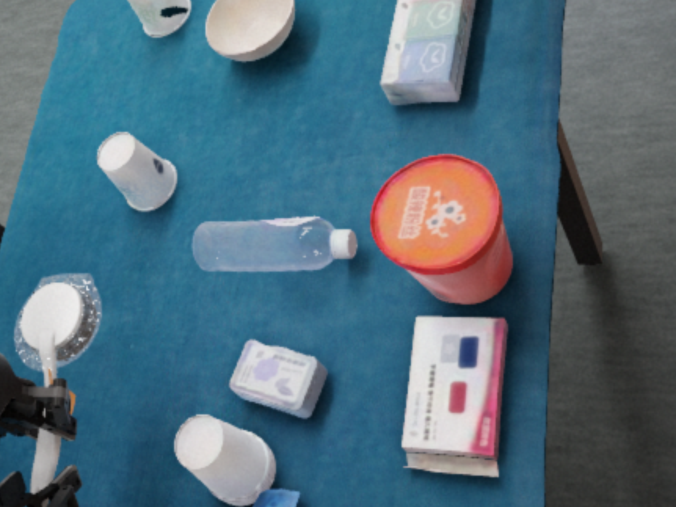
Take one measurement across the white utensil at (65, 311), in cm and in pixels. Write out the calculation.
Actual size ≈ 10.4 cm
Edge pixels: (20, 357), (93, 284)
Size in the image = √((93 − 20)² + (357 − 284)²) = 103 px
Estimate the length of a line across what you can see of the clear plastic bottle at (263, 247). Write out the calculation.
Actual size ≈ 5.5 cm
Edge pixels: (262, 219), (265, 271)
Size in the image = √((265 − 262)² + (271 − 219)²) = 52 px
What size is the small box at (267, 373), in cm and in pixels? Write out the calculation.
Actual size ≈ 9.2 cm
Edge pixels: (237, 364), (321, 391)
Size in the image = √((321 − 237)² + (391 − 364)²) = 88 px
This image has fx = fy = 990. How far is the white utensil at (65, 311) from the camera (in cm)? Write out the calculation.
Distance from the camera = focal length × actual size ÷ size in the image = 990 × 10.4 ÷ 103 = 100.0 cm
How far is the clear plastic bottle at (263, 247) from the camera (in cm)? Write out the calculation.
Distance from the camera = focal length × actual size ÷ size in the image = 990 × 5.5 ÷ 52 = 104.7 cm
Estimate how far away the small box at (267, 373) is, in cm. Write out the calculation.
Distance from the camera = focal length × actual size ÷ size in the image = 990 × 9.2 ÷ 88 = 103.5 cm
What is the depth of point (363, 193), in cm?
109.3
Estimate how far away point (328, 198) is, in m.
1.112
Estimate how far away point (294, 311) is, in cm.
106.8
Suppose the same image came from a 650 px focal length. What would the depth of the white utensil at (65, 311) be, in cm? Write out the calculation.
Distance from the camera = focal length × actual size ÷ size in the image = 650 × 10.4 ÷ 103 = 65.6 cm
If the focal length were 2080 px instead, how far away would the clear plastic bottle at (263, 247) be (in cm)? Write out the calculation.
Distance from the camera = focal length × actual size ÷ size in the image = 2080 × 5.5 ÷ 52 = 220.0 cm
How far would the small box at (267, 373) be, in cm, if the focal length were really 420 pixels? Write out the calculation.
Distance from the camera = focal length × actual size ÷ size in the image = 420 × 9.2 ÷ 88 = 43.9 cm
